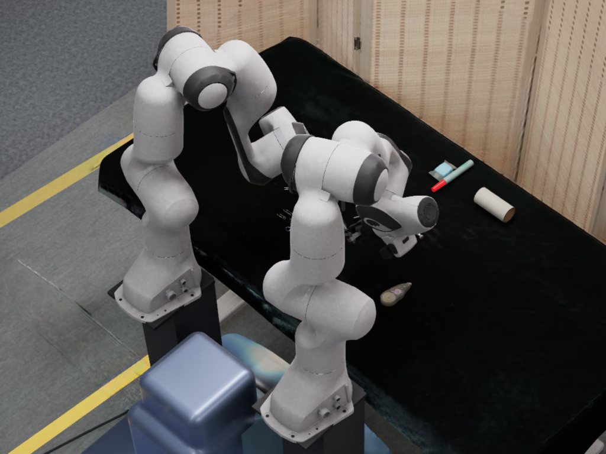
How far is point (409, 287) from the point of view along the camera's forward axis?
3341mm

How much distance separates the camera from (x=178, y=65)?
2.90 metres

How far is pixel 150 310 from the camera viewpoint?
3295 millimetres

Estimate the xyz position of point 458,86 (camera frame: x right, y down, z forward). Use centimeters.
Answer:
(44.9, -40.8, 396.0)

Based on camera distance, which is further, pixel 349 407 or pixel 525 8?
pixel 525 8

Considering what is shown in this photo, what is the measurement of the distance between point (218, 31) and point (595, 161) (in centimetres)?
137.5

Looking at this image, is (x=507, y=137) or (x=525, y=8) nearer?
(x=525, y=8)

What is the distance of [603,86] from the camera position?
346.4 centimetres

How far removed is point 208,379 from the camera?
10.412 ft

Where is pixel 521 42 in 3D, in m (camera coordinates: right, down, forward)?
(0.615, -0.518, 3.857)

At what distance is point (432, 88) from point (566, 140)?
0.42 m

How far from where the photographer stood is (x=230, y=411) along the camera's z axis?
3183 mm

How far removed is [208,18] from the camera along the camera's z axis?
14.254 feet

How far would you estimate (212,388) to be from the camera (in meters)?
3.16

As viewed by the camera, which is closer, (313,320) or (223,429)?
(313,320)

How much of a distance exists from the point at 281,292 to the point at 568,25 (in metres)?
1.25

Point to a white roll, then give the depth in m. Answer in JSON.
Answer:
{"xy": [495, 201], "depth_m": 3.469}

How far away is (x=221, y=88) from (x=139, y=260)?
605mm
